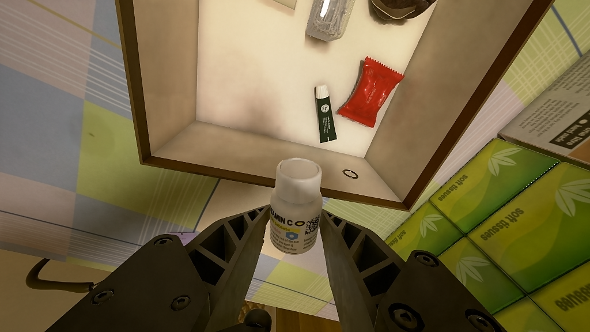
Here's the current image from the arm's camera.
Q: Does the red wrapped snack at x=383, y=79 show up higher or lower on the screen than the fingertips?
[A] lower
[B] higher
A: [B] higher
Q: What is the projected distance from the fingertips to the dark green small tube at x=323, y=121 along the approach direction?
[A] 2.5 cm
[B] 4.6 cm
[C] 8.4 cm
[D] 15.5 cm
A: [D] 15.5 cm
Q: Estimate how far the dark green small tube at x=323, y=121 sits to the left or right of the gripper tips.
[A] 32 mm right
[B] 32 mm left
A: [A] 32 mm right
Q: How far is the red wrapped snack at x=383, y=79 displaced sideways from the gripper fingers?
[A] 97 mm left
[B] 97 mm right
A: [B] 97 mm right
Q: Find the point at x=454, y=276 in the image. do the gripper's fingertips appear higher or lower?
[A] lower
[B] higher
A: [B] higher
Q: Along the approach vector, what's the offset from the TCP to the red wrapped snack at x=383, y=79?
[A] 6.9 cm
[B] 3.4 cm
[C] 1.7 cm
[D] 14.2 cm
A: [D] 14.2 cm
